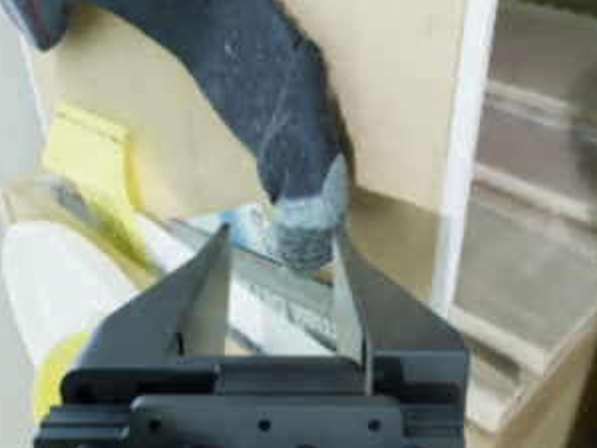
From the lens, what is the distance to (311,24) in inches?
9.48

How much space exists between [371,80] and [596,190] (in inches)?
10.83

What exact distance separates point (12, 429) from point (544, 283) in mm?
618

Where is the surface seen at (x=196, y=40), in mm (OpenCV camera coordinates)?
(-43, -77, 274)

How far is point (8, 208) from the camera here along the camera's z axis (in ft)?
1.61

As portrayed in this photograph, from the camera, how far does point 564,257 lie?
381mm

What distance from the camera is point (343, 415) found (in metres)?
0.12

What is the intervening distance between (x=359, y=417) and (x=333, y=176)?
4.13 inches

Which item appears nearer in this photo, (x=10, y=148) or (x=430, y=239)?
(x=430, y=239)

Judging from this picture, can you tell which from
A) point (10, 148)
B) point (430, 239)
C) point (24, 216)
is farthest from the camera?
point (10, 148)

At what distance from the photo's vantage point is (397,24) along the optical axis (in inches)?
8.38

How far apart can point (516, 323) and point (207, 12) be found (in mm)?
214

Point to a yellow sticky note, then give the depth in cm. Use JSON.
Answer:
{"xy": [76, 158], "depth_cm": 41.2}

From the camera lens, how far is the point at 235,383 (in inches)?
5.08

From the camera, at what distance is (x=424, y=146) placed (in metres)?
0.23

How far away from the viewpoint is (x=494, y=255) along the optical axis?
1.257 ft

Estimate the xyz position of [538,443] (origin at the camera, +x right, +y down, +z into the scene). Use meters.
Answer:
(0.130, 0.118, 0.360)
